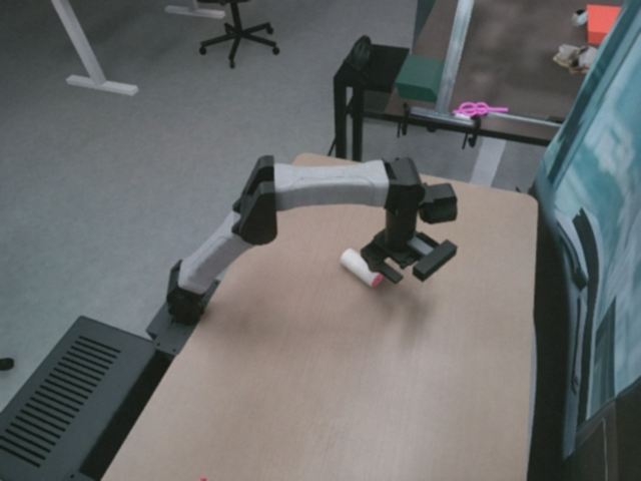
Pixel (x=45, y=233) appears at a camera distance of 213 cm.
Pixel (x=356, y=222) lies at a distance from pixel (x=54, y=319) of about 150 cm.
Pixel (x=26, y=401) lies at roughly 103 cm from the camera.
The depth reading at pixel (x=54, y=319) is 181 cm.
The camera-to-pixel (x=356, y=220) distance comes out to 108 cm.
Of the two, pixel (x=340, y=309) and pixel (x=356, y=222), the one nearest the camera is pixel (x=340, y=309).
